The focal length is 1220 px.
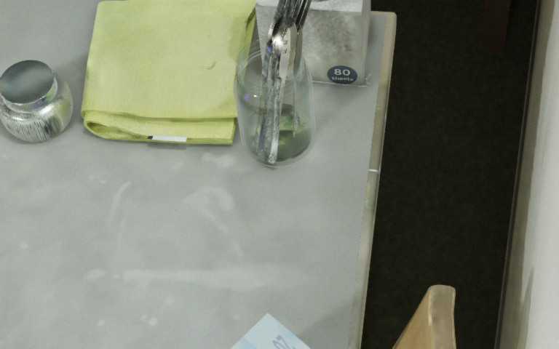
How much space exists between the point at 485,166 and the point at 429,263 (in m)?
0.23

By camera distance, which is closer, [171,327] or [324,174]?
[171,327]

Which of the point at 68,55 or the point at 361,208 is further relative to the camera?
the point at 68,55

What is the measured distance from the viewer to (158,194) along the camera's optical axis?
4.292 ft

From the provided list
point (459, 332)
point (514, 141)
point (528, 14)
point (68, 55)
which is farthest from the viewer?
point (528, 14)

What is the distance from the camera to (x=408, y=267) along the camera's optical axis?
2.10m

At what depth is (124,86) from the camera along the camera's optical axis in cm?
135.1

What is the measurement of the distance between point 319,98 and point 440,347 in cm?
41.0

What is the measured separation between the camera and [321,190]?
4.257 ft

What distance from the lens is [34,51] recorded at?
1.43 m

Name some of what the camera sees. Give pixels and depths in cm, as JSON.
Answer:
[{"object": "round container", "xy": [54, 118], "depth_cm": 133.3}, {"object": "grey utensil", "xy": [296, 61], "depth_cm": 122.2}, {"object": "clear glass jar", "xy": [278, 141], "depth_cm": 126.7}, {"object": "fork", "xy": [286, 18], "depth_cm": 122.9}, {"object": "silver round lid", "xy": [25, 78], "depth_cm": 132.8}]

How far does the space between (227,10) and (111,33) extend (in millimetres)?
135

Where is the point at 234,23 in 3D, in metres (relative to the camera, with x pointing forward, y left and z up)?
(1.398, 0.051, 0.172)

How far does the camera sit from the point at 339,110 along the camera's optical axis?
1.35m

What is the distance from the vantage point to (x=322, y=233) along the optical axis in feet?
4.16

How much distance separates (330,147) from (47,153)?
31.1cm

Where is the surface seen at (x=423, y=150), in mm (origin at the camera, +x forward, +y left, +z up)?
(2226, -261, 44)

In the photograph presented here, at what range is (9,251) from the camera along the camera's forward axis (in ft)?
4.20
